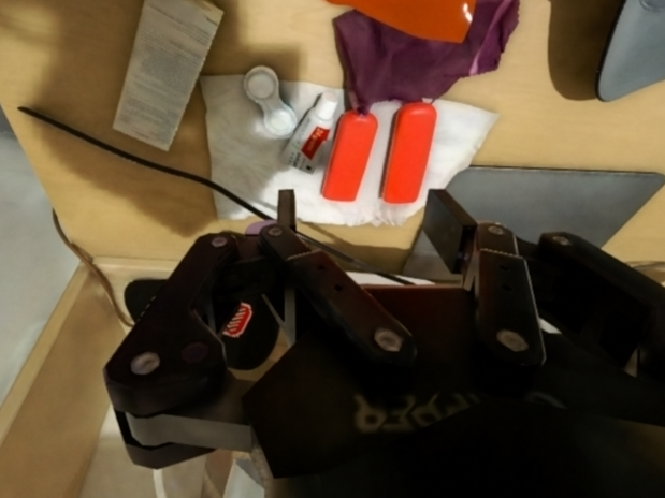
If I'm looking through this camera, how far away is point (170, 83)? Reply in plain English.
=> About 25.5 cm.
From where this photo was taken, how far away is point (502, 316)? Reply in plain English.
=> Its depth is about 8.6 cm.
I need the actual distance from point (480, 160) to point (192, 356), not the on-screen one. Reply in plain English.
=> 38.8 cm
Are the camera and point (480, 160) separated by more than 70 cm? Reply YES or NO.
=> NO
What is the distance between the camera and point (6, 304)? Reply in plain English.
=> Roughly 63.0 cm from the viewpoint.
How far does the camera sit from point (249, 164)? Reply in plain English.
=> Its depth is about 36.2 cm.
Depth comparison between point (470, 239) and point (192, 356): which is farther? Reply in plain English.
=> Point (470, 239) is more distant.
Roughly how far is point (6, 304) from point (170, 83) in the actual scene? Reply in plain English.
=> Estimated: 67.6 cm.
